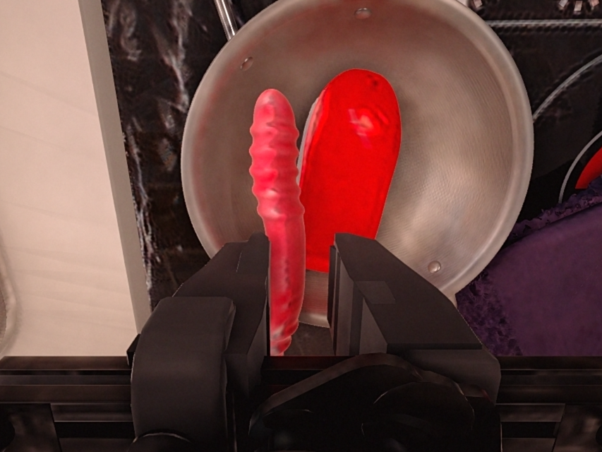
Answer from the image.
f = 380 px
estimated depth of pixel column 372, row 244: 3 inches.
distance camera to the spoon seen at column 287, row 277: 4 inches.
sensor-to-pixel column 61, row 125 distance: 5 inches.
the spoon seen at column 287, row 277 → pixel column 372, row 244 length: 1 inch.
